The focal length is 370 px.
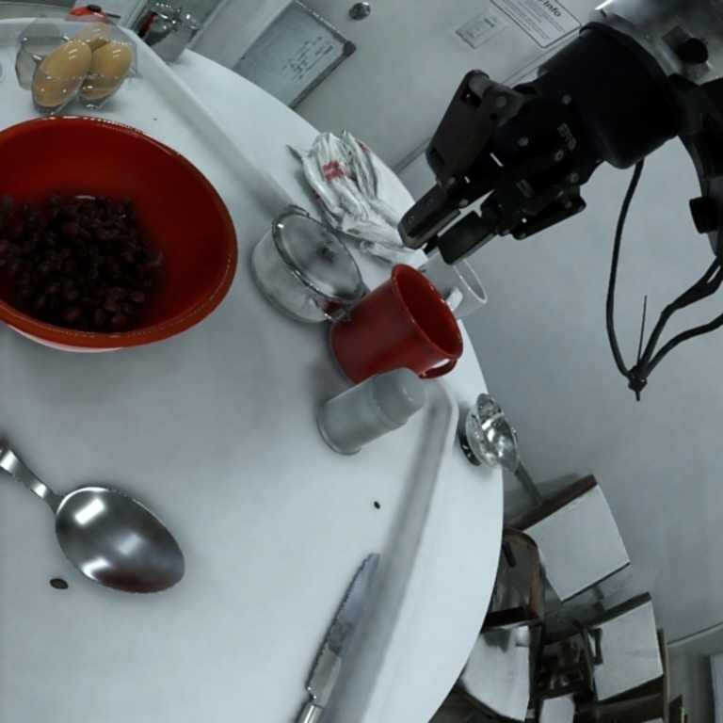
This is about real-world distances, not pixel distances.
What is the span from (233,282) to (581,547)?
118.9 cm

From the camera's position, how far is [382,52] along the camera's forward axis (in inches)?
27.64

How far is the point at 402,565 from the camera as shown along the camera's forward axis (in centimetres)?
21.9

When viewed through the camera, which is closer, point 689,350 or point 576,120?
point 576,120

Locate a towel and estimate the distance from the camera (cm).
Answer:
(381,195), 40.3 cm

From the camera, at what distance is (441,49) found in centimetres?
65.0

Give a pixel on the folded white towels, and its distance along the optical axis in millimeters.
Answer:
(332, 185), 410 millimeters

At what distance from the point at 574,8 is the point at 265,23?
0.728 m

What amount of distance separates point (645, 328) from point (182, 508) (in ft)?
3.205

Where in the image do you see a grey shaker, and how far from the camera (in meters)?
(343,427), 0.240 meters

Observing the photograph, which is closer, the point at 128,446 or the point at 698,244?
the point at 128,446

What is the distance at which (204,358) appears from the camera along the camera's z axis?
209 millimetres

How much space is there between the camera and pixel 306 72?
2.568 feet

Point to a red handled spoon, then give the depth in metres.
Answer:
(92,538), 0.113 metres

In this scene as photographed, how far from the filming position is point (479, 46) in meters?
0.613

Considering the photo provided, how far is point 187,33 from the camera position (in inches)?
12.41

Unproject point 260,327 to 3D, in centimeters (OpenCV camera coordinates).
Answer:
(-7.3, -2.5, 25.7)

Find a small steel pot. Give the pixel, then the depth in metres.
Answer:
(298, 304), 0.272 metres

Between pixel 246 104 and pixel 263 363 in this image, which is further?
pixel 246 104

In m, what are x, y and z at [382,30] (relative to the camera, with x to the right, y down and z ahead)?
(0.055, -0.859, 0.673)

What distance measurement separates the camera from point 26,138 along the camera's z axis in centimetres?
10.9

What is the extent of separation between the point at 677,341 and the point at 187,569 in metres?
0.321
